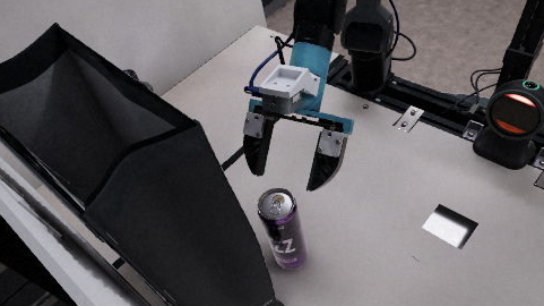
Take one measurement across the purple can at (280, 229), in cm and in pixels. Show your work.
True size ≈ 5.4 cm
Edge pixels: (266, 235), (300, 222)
Apparent size = √((300 − 266)² + (235 − 222)²) = 36 px
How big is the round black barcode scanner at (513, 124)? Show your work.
True size ≈ 15.9 cm
Edge pixels: (496, 164), (532, 81)
Apparent size = √((532 − 496)² + (164 − 81)²) = 90 px
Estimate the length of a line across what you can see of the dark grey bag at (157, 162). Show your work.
True size ≈ 10.9 cm
Edge pixels: (90, 231), (198, 122)
Apparent size = √((198 − 90)² + (231 − 122)²) = 153 px
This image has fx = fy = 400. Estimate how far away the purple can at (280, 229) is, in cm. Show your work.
Depth = focal length × true size / apparent size = 400 × 5.4 / 36 = 60.0 cm
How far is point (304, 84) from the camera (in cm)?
52.3
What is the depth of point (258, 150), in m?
0.61
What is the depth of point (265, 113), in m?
0.60
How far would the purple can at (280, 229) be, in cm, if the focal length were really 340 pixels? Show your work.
Depth = focal length × true size / apparent size = 340 × 5.4 / 36 = 51.0 cm
